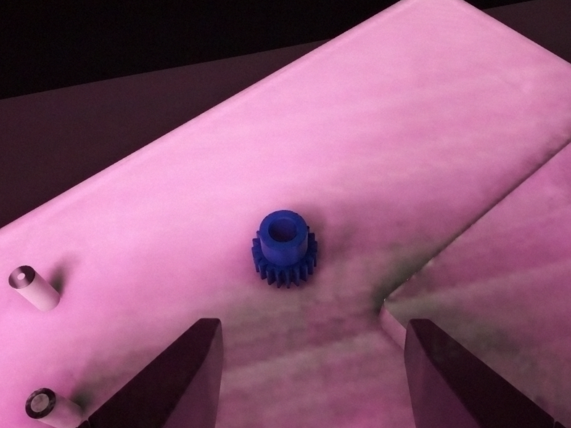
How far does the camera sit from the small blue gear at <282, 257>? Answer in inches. around 6.1 inches
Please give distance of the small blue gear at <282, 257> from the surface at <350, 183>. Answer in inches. around 2.0 inches
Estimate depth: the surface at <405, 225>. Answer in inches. around 7.0 inches
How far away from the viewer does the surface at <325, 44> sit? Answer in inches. around 9.2 inches
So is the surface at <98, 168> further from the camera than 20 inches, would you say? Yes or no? no
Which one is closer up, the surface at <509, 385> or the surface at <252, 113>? the surface at <509, 385>
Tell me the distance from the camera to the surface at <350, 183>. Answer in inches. around 7.4 inches
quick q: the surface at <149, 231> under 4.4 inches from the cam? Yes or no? no
